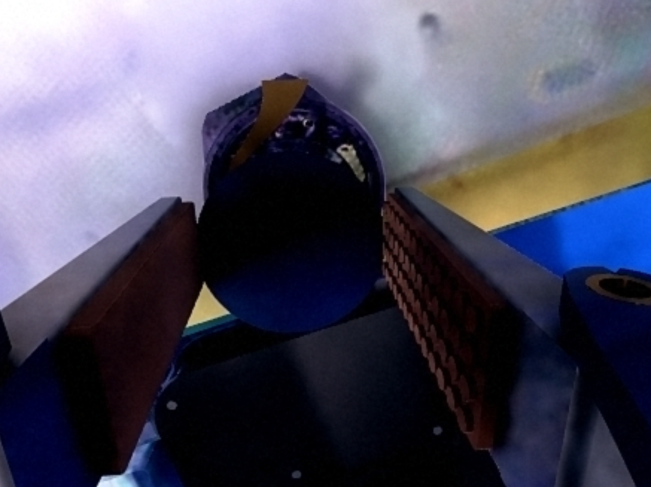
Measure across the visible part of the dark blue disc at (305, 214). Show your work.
True span ≈ 3.9 cm
Endpoints: (223, 176), (382, 250)
Apparent span = √((382 − 223)² + (250 − 176)²) = 175 px
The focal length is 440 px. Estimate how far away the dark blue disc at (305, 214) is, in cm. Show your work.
Depth = focal length × true span / apparent span = 440 × 3.9 / 175 = 9.8 cm
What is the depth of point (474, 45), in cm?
11.5
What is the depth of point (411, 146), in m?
0.120
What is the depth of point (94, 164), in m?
0.117
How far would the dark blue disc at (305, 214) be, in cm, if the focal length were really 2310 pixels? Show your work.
Depth = focal length × true span / apparent span = 2310 × 3.9 / 175 = 51.5 cm
